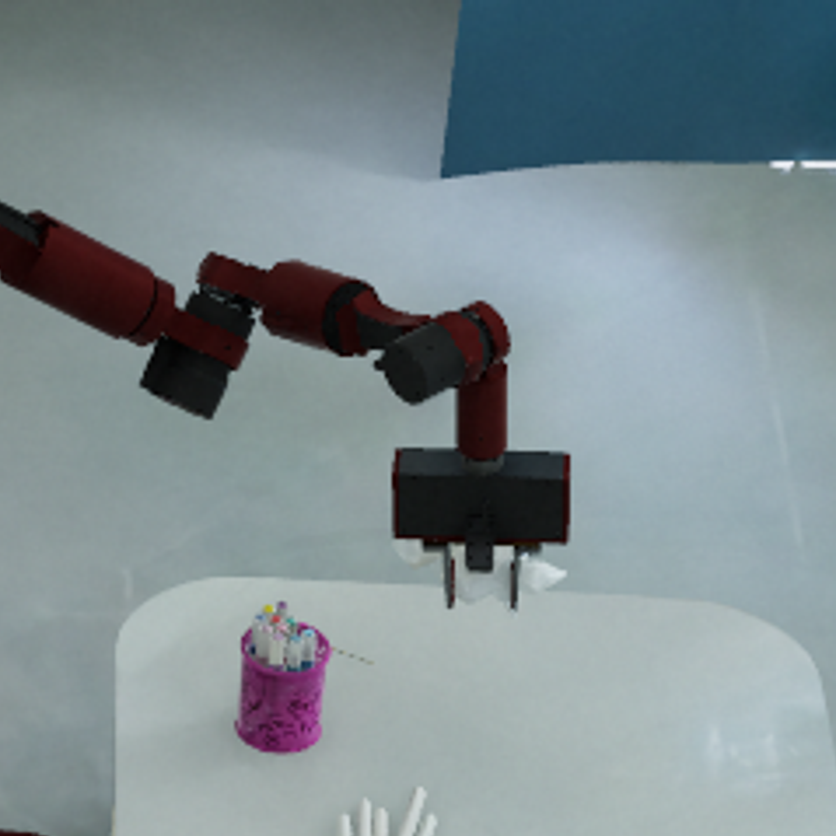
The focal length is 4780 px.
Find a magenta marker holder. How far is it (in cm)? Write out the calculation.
Pixel: (267, 725)
Opposite edges: (241, 684), (324, 691)
Apparent size = √((324 − 241)² + (691 − 684)²) = 83 px
Actual size ≈ 7.8 cm
Depth = focal length × actual size / apparent size = 4780 × 7.8 / 83 = 449.2 cm
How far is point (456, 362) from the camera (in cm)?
418.7
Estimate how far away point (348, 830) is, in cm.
443.0
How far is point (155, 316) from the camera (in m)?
4.35
